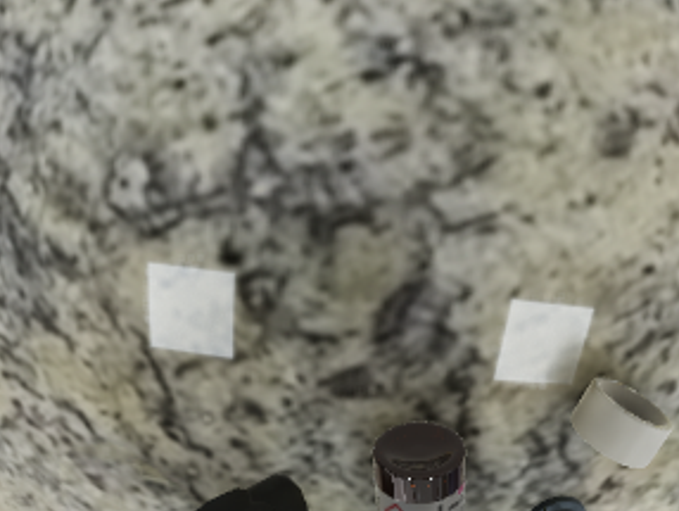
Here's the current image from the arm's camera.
Quick one: depth of the white bottle cap @ [627, 443]? No need to be exact. Answer: 10 centimetres
Distance of the dark glass vial @ [423, 497] from the lens? No need to be exact. Answer: 10 centimetres
For this image, determine the depth of the surface at [100, 60]. No need to be exact. Answer: 10 centimetres
Give an estimate of the distance between the white bottle cap @ [627, 443] and the surface at [540, 162]. No need to be exact. Answer: 6 centimetres
